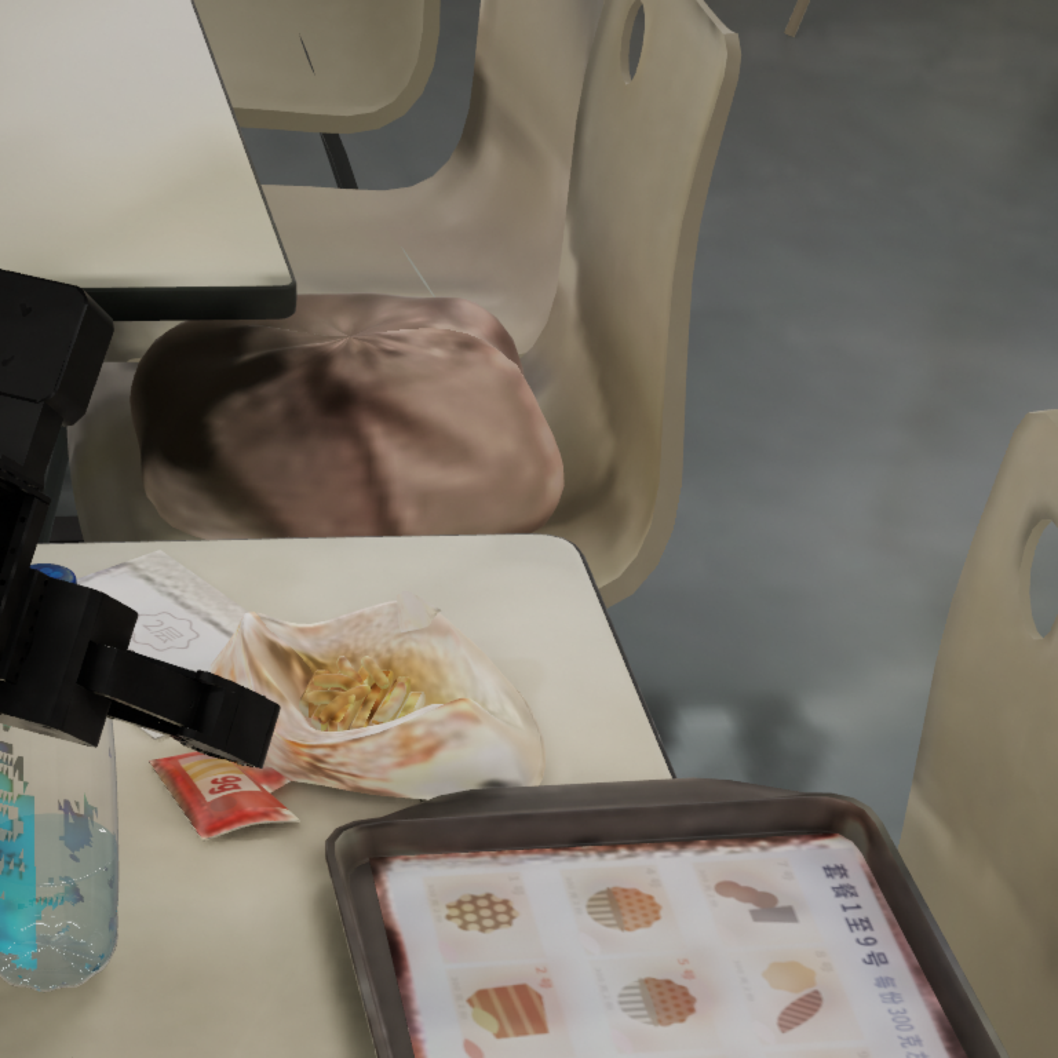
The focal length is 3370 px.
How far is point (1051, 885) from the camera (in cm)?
196.4
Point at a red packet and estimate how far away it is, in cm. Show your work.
Location: (208, 796)
Edge pixels: (175, 801), (287, 778)
Span in pixels = √((287 − 175)² + (801 − 778)²) = 114 px
True span ≈ 6.1 cm
Depth = focal length × true span ÷ span in pixels = 3370 × 6.1 ÷ 114 = 180.3 cm
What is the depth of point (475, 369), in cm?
273.5
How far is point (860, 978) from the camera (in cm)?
164.9
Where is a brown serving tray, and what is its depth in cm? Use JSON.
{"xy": [792, 813], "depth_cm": 176.9}
